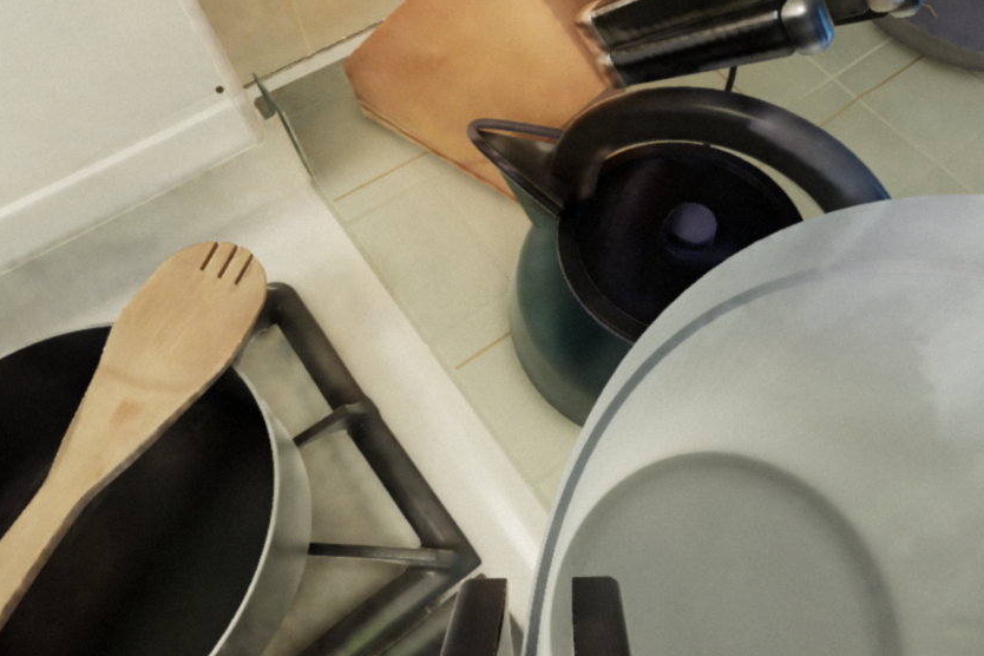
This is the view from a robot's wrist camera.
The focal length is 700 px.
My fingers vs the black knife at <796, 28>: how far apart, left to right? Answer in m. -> Just about 0.094m to the right.
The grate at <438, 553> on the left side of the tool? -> Yes.
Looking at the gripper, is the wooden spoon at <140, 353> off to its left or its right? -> I'd say left.
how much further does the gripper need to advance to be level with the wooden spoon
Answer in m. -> Estimated 0.230m.
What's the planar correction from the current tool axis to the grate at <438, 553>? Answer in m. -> It's 0.063m to the left and 0.129m down in the gripper's frame.
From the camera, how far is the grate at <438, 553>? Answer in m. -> The camera is 0.373m from the grate at <438, 553>.
